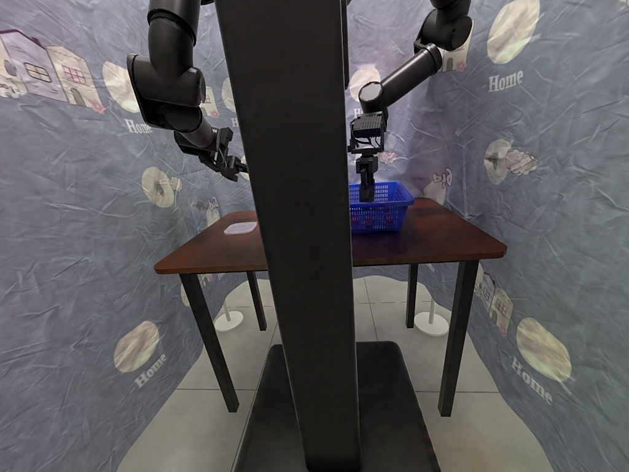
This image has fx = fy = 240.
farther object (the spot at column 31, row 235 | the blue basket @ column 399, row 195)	the blue basket @ column 399, row 195
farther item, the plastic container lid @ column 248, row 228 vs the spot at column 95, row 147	the plastic container lid @ column 248, row 228
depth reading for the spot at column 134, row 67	17.8 inches
